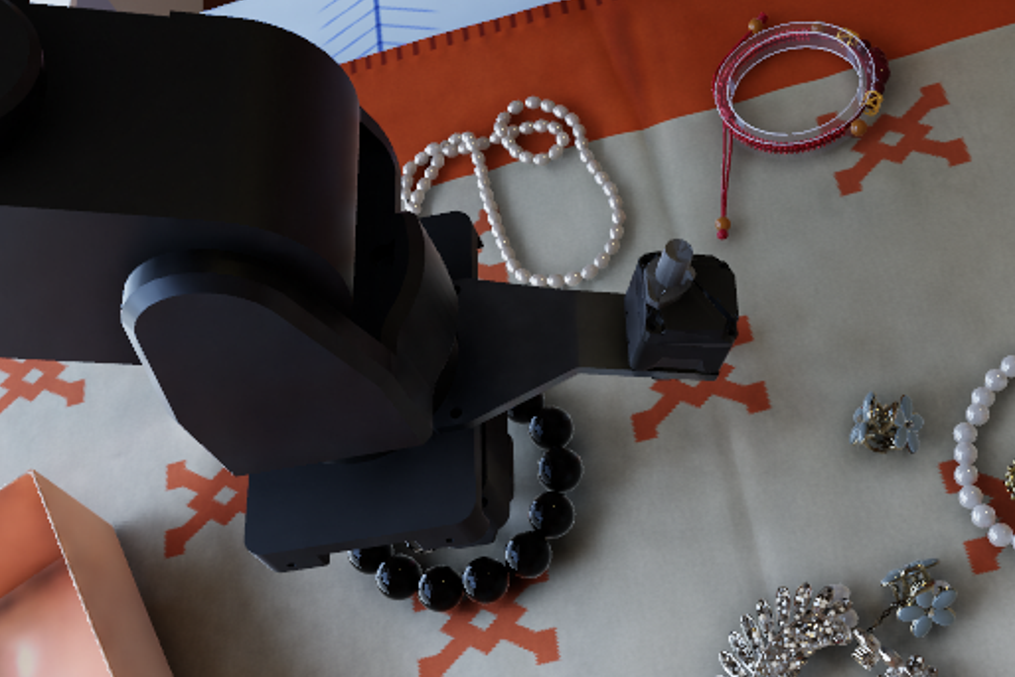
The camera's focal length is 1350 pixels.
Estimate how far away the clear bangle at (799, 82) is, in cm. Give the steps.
Real size ≈ 6.0 cm
Endpoints: (717, 82), (874, 82)
Size in pixels = 874 - 717 = 157 px
Distance = focal length * real size / size in pixels = 1350 * 6.0 / 157 = 51.6 cm
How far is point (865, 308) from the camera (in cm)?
46.8
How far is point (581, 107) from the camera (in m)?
0.545
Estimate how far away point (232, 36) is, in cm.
29.7
